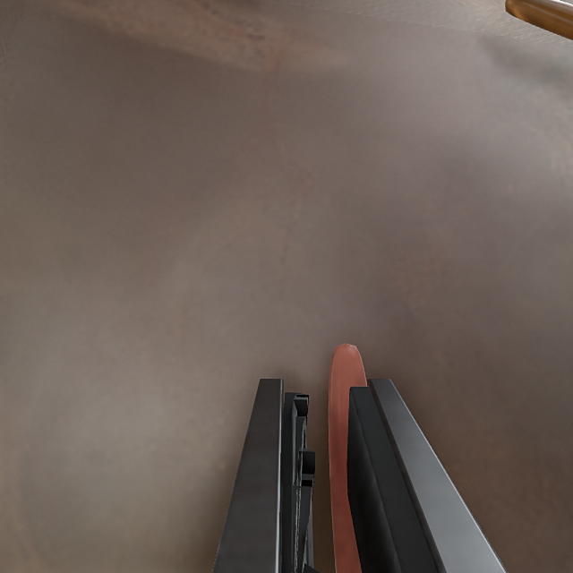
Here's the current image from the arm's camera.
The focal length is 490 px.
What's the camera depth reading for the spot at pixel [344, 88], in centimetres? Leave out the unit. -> 10.2
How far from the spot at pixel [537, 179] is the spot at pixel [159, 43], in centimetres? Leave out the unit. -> 8.3
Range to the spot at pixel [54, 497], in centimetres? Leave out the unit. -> 8.3
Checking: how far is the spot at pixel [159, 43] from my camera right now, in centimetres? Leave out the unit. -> 10.4
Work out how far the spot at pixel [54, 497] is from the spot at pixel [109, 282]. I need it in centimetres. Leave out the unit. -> 3.8
